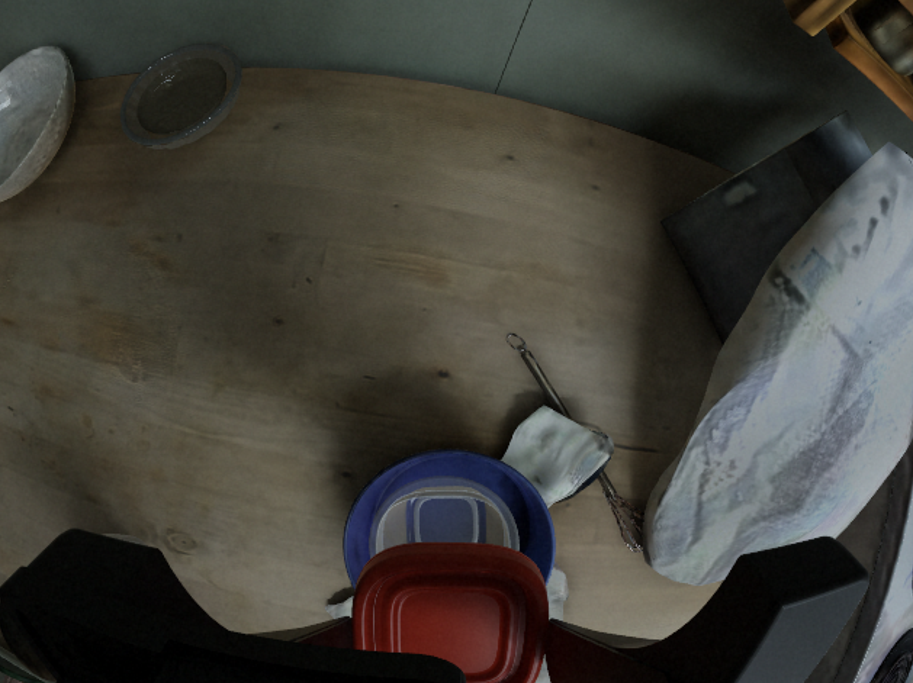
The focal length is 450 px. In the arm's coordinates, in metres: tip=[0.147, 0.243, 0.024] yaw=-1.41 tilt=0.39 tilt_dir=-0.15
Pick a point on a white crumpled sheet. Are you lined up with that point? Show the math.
White crumpled sheet: at (820, 376)
Spot straight below the gripper: (424, 533)
Error right in the image ≈ 0.204 m
Error up in the image ≈ 0.091 m
Image right, in the arm's axes = (cos(yaw), sin(yaw)) = (cos(-1.41), sin(-1.41)) = (0.160, -0.987)
Image up, in the arm's axes = (-sin(yaw), cos(yaw)) = (0.987, 0.160)
Move = error right × image right + error up × image up = 0.204 × (0.160, -0.987) + 0.091 × (0.987, 0.160) = (0.122, -0.187) m
Goal = tip + move = (0.147, 0.243) + (0.122, -0.187) = (0.269, 0.056) m
Length of the move = √(0.122² + (-0.187)²) = 0.223 m
Lined up (within 0.02 m)? 0.223 ≥ 0.02, so no
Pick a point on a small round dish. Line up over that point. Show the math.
Small round dish: at (169, 89)
Spot straight below the gripper: (424, 533)
Error right in the image ≈ -0.202 m
Error up in the image ≈ 0.309 m
Image right, in the arm's axes = (cos(yaw), sin(yaw)) = (cos(-1.41), sin(-1.41)) = (0.160, -0.987)
Image up, in the arm's axes = (-sin(yaw), cos(yaw)) = (0.987, 0.160)
Move = error right × image right + error up × image up = -0.202 × (0.160, -0.987) + 0.309 × (0.987, 0.160) = (0.273, 0.249) m
Goal = tip + move = (0.147, 0.243) + (0.273, 0.249) = (0.420, 0.492) m
Length of the move = √(0.273² + 0.249²) = 0.369 m
Lined up before the move (within 0.02 m)? 0.369 ≥ 0.02, so no
